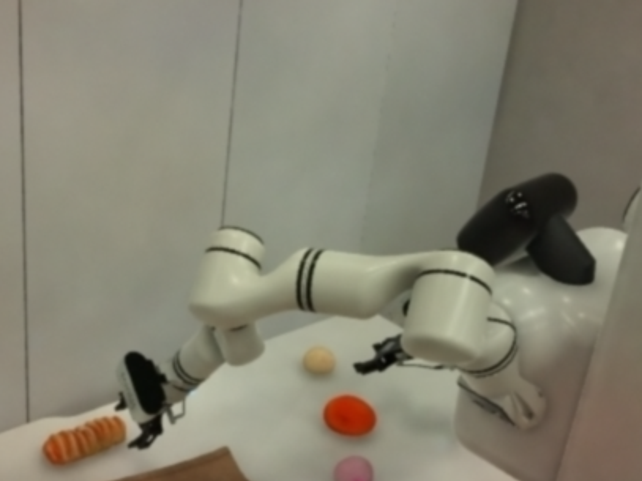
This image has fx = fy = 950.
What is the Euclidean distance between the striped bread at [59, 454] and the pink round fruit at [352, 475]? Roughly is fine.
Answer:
I get 0.5 m.
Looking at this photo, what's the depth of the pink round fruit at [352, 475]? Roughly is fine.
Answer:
It's about 1.5 m away.
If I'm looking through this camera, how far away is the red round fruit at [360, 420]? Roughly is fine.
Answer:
1.7 m, roughly.
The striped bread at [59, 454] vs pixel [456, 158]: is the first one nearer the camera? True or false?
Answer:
True
